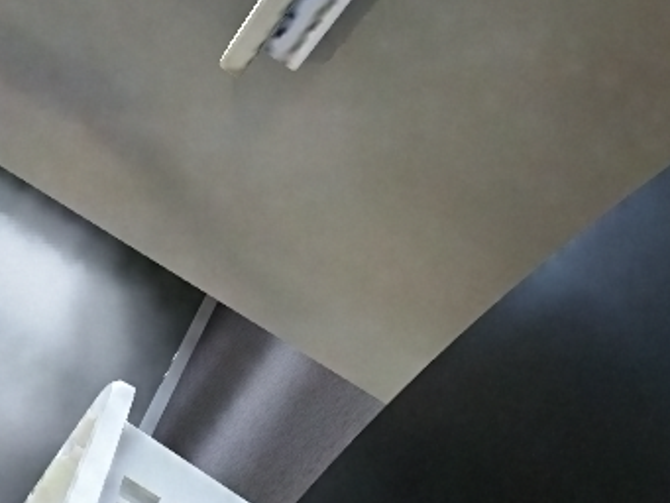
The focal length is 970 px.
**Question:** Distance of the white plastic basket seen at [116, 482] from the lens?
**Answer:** 33.0 centimeters

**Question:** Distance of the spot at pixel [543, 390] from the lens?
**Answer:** 32.8 centimeters

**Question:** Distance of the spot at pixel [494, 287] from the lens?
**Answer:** 86.4 centimeters

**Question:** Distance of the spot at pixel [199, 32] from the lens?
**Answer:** 74.5 centimeters

